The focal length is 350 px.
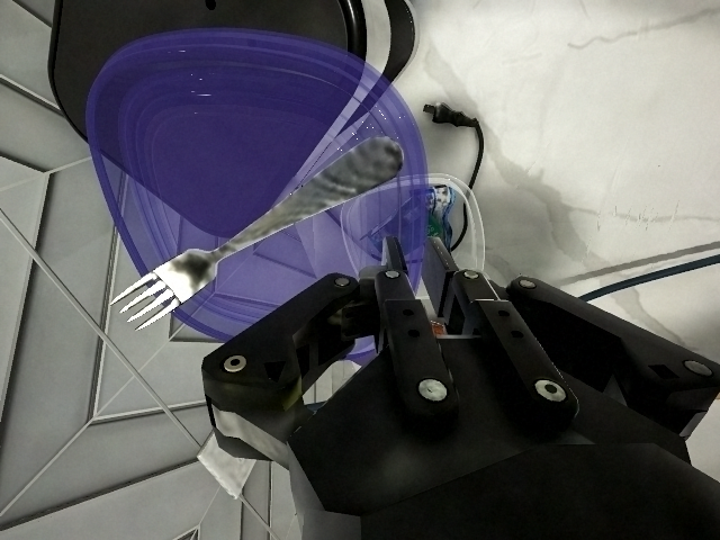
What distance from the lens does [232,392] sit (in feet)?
0.264

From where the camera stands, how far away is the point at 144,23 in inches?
6.70

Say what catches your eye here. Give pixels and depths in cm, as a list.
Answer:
- steel fork (358, 176): 14.7 cm
- black power cord (456, 119): 37.3 cm
- dark blue cable (587, 295): 39.3 cm

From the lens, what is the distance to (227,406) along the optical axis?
0.083 meters

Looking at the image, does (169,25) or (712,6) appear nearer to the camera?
(169,25)

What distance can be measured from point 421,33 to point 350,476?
1.327ft

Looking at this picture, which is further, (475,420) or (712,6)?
(712,6)

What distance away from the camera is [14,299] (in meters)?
0.211

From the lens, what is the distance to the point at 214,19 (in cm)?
16.2

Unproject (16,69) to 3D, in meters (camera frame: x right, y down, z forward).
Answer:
(-0.218, -0.127, 0.224)

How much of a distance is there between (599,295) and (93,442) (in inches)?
18.85

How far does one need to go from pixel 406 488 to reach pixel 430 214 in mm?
399

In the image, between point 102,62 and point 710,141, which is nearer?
point 102,62

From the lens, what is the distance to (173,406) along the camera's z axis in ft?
0.994

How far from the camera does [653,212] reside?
0.391 metres

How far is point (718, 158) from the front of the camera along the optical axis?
35.0 cm

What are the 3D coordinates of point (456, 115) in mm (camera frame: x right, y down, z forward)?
(101, -162, 371)

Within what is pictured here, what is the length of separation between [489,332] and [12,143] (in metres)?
0.294
